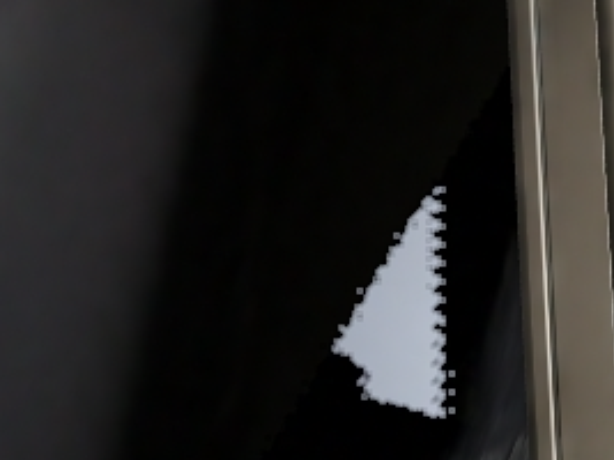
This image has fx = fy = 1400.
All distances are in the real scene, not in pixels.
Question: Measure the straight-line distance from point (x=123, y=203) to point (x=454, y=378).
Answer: Straight line: 17.9 centimeters.

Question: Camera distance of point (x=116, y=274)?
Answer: Its depth is about 11.8 centimeters.

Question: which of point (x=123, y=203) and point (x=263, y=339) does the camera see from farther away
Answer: Point (x=263, y=339) is the farther one.

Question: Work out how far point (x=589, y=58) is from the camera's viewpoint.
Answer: Point (x=589, y=58) sits about 9.6 centimeters away.

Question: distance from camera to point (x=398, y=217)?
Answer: Depth: 20.9 centimeters.

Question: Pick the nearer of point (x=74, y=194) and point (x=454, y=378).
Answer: point (x=74, y=194)

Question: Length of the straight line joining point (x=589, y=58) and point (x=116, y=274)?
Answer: Roughly 4.4 centimeters in a straight line.

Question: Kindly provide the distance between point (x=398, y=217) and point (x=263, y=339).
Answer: I'd say 5.5 centimeters.

